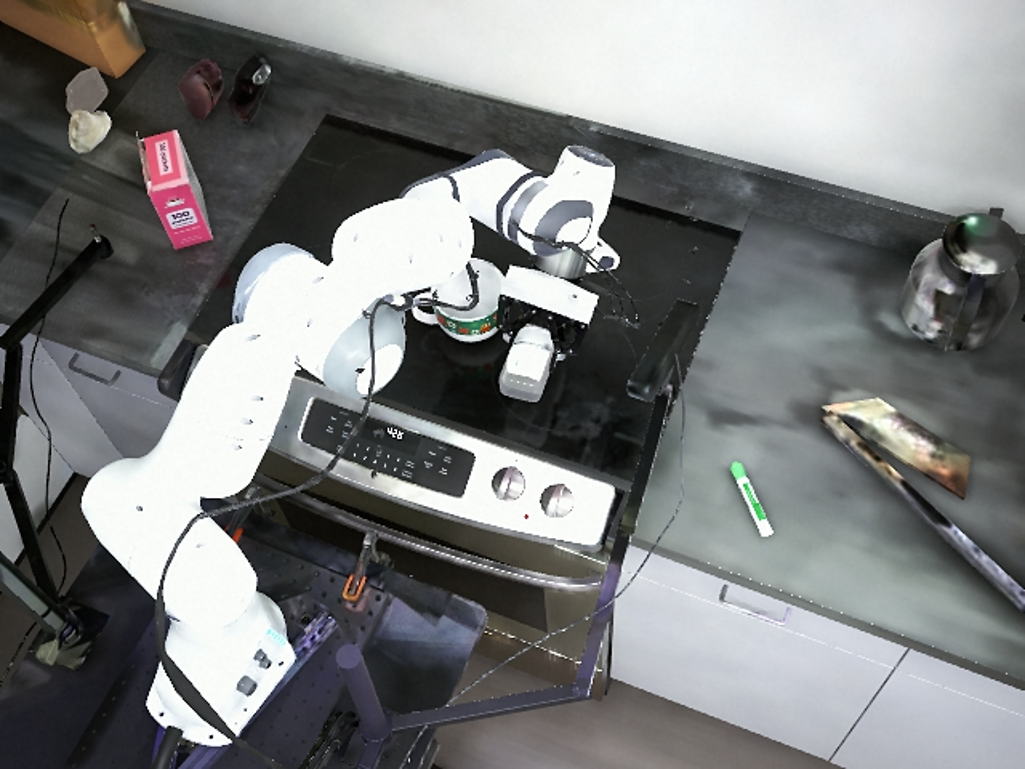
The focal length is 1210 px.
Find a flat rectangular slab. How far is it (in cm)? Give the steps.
Position in the image: (870, 412)
Edges: (847, 402), (967, 479)
Apparent size = √((967 − 847)² + (479 − 402)²) = 143 px
Physical size ≈ 20.7 cm
Distance = focal length × physical size / apparent size = 1210 × 20.7 / 143 = 175.2 cm
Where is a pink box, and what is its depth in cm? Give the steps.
Position in the image: (173, 183)
Edges: (155, 134), (192, 245)
Apparent size = √((192 − 155)² + (245 − 134)²) = 117 px
Physical size ≈ 19.4 cm
Distance = focal length × physical size / apparent size = 1210 × 19.4 / 117 = 200.6 cm
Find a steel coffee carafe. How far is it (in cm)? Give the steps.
Position in the image: (976, 273)
Edges: (932, 345), (1001, 208)
Apparent size = √((1001 − 932)² + (345 − 208)²) = 153 px
Physical size ≈ 23.3 cm
Distance = focal length × physical size / apparent size = 1210 × 23.3 / 153 = 184.3 cm
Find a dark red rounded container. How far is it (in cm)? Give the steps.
Position in the image: (196, 87)
Edges: (186, 108), (216, 65)
Apparent size = √((216 − 186)² + (108 − 65)²) = 52 px
Physical size ≈ 9.8 cm
Distance = focal length × physical size / apparent size = 1210 × 9.8 / 52 = 228.0 cm
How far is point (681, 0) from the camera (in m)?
1.790
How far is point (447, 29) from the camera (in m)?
2.035
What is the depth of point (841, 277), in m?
2.003
